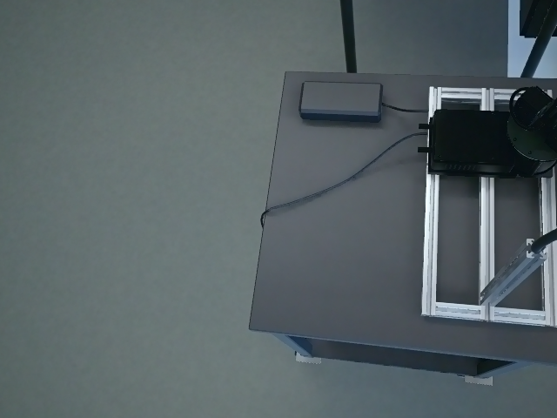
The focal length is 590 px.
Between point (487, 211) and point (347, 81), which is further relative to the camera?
point (347, 81)

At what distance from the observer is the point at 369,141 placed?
0.999 m

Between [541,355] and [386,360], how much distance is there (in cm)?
60.2

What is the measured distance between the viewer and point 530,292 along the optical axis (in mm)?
879

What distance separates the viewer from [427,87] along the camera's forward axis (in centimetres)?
101.4

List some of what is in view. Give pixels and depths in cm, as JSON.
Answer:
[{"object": "power supply brick", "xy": [320, 104], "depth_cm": 99.8}]

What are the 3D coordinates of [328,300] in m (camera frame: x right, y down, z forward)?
(0.079, 0.143, 0.924)

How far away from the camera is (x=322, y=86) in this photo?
100.8 cm

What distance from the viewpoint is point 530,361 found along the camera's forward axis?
849 mm

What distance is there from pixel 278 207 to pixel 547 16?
914 millimetres

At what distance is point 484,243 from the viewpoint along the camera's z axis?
2.926 feet

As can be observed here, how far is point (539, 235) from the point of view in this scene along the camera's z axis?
0.904 m

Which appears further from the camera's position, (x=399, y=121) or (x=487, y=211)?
(x=399, y=121)

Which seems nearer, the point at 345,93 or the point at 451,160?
the point at 451,160

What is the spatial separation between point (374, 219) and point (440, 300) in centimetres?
16.5

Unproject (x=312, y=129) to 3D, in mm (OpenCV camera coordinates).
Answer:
(59, -139, 1024)

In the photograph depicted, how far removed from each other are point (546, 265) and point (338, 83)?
0.442 meters

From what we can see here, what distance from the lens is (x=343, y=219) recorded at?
962 mm
